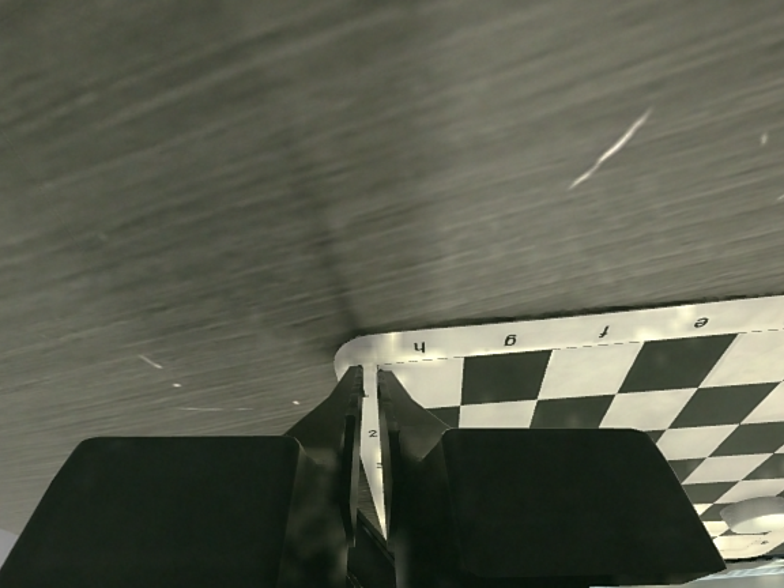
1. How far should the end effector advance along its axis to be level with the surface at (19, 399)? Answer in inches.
0.3
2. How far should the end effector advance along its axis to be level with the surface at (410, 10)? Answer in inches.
0.8
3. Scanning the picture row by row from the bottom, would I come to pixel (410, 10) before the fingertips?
no
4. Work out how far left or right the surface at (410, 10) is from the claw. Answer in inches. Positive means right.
0.4
